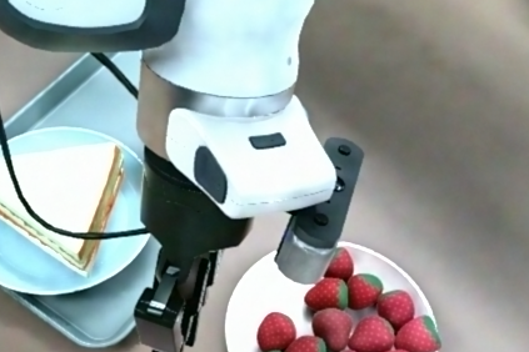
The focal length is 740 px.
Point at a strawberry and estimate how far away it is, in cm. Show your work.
Pixel: (279, 335)
Endpoints: (256, 332), (296, 332)
Size in pixels = 296 - 256 = 40 px
True size ≈ 3.4 cm
Distance = focal length · true size / size in pixels = 740 · 3.4 / 40 = 62.9 cm
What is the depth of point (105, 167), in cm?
65.6
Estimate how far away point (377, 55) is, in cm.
82.8
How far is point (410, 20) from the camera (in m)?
0.855
